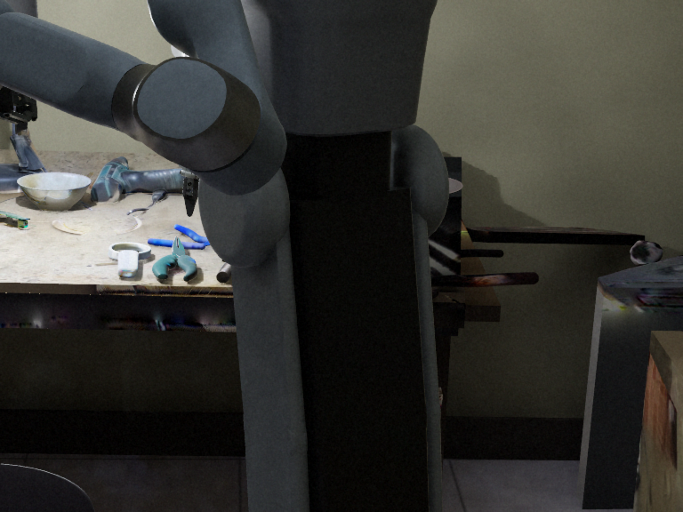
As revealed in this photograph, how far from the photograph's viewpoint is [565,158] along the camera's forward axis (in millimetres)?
2964

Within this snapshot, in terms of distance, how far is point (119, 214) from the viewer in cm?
249.8

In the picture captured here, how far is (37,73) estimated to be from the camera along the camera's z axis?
4.865 feet

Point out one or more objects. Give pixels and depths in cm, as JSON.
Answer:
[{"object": "white magnifier", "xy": [132, 255], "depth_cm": 223.4}, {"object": "white bowl", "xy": [69, 191], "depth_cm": 246.9}, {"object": "blue handled pliers", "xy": [195, 237], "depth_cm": 236.2}, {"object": "green handled needle nose pliers", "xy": [160, 270], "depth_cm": 218.0}, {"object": "cordless drill", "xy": [111, 173], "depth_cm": 259.4}]

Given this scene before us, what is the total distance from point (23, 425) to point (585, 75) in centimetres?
128.6

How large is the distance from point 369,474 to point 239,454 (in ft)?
4.410

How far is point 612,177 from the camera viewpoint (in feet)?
9.773

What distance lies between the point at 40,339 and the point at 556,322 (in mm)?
1011

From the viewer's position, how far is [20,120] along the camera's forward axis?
5.984 ft

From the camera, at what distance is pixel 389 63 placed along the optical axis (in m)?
1.695

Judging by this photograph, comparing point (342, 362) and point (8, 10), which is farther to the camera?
point (342, 362)

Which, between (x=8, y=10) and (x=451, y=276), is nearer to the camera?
(x=8, y=10)

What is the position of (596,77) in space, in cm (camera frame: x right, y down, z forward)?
(47.9, -33.5, 291.9)

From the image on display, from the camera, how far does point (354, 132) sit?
1.702 metres

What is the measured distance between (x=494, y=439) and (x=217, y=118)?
6.191 feet

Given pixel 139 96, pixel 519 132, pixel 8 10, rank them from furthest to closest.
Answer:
1. pixel 519 132
2. pixel 8 10
3. pixel 139 96

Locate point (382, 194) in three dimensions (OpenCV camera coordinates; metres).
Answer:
(0.047, -0.070, 1.767)

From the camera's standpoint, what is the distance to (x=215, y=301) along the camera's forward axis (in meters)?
2.184
